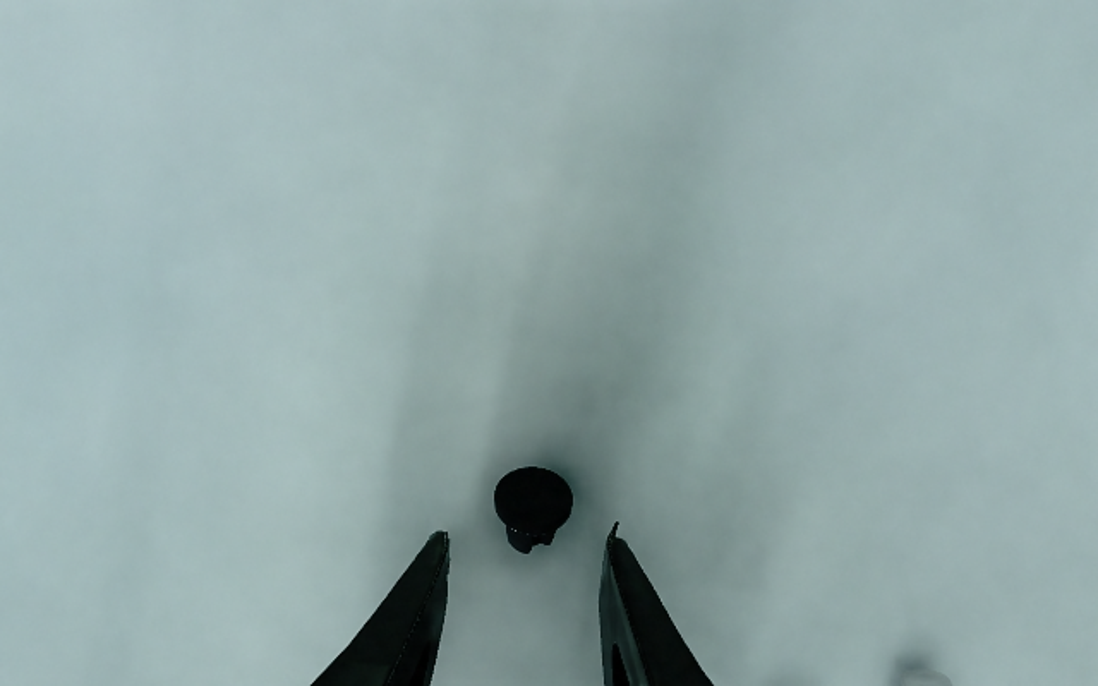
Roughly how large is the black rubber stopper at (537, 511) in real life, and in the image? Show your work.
Actual size ≈ 1.9 cm
Opposite edges: (519, 468), (550, 542)
Apparent size = √((550 − 519)² + (542 − 468)²) = 80 px
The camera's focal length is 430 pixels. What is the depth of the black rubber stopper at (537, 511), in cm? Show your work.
Distance = focal length × actual size ÷ apparent size = 430 × 1.9 ÷ 80 = 10.2 cm
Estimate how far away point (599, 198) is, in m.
0.11
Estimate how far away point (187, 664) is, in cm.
12.0
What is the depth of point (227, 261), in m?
0.11
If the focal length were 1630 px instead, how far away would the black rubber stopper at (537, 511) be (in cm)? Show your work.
Distance = focal length × actual size ÷ apparent size = 1630 × 1.9 ÷ 80 = 38.7 cm
